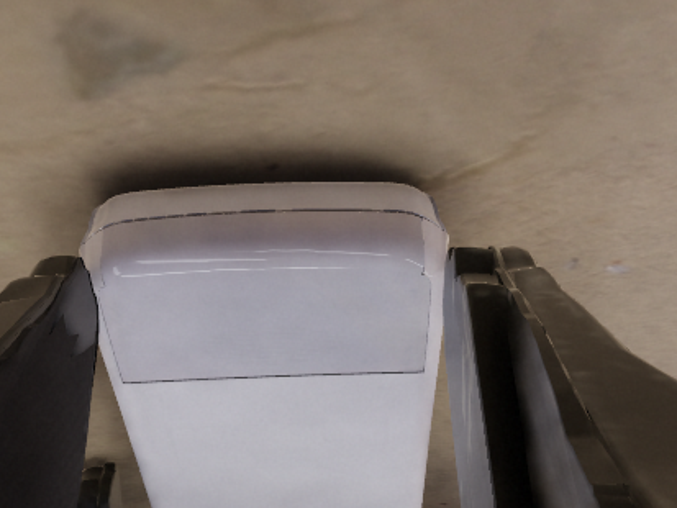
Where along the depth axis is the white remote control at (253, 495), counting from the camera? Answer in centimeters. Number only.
27.1

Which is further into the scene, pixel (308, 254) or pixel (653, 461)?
pixel (308, 254)

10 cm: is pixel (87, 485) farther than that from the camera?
yes

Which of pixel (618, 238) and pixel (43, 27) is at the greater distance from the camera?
pixel (618, 238)

